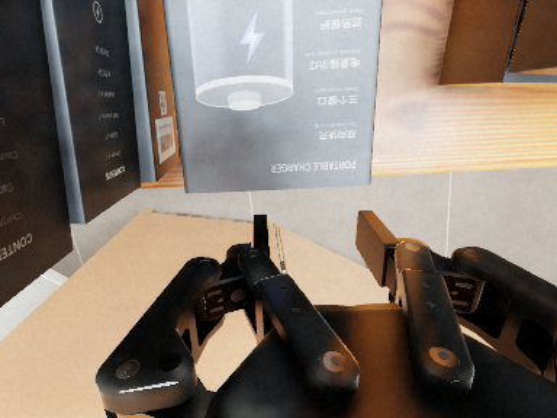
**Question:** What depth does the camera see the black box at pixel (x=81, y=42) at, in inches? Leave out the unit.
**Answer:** 4

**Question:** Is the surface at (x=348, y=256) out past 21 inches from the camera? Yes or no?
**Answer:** Yes.

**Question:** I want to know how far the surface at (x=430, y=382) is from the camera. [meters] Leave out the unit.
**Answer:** 0.07

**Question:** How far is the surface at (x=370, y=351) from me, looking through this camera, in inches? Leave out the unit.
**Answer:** 3

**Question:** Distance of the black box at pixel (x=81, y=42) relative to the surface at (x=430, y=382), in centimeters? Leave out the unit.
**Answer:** 14

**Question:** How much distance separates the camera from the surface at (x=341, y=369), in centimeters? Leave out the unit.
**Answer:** 7

